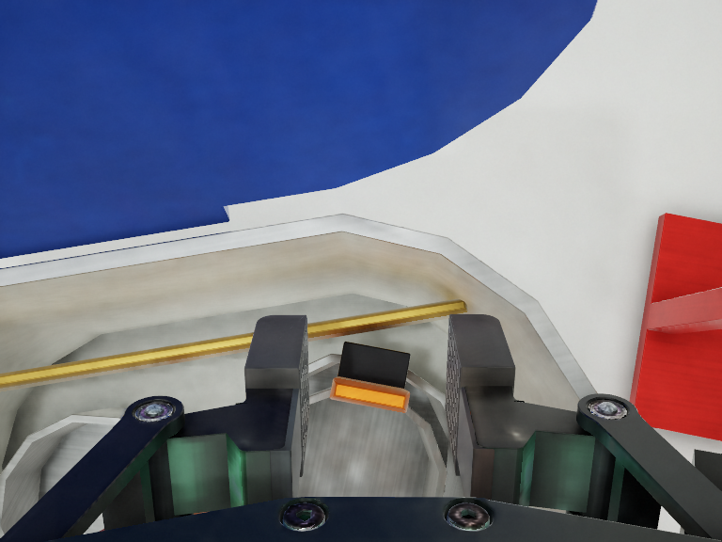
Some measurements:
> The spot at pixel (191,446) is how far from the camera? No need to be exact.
11 centimetres
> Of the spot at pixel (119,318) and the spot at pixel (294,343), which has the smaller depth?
the spot at pixel (294,343)
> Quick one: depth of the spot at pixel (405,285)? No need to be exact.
19 centimetres
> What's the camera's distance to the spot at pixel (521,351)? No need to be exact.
16 centimetres
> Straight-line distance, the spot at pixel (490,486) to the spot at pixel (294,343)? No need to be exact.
4 centimetres
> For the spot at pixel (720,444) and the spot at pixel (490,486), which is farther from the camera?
the spot at pixel (720,444)
